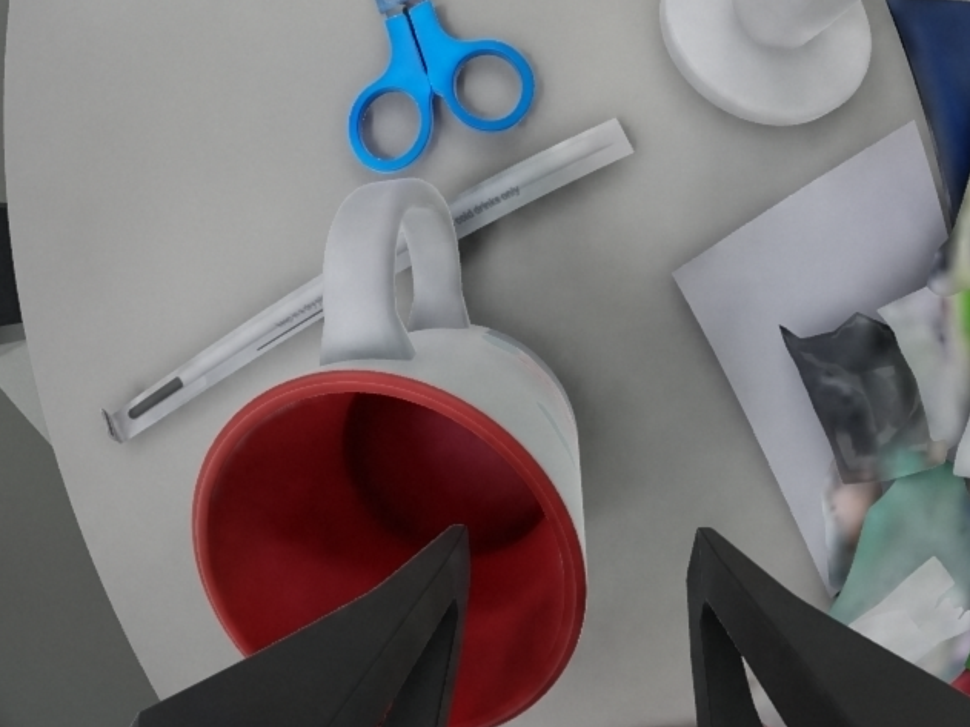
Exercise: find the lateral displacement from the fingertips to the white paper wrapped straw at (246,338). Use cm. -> It comes to 11.0 cm to the left.
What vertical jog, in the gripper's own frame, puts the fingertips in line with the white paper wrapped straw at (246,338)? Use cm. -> You'd move 1.5 cm up.
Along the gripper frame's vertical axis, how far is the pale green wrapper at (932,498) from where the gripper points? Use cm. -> It's 3.2 cm down in the gripper's frame.
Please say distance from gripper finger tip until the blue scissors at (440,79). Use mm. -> 144 mm away.
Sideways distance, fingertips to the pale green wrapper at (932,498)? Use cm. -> 12.4 cm to the right.
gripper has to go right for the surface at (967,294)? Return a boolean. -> True
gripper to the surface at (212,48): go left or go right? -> Looks like left.
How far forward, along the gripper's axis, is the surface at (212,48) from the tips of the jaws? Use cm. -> About 11.4 cm.
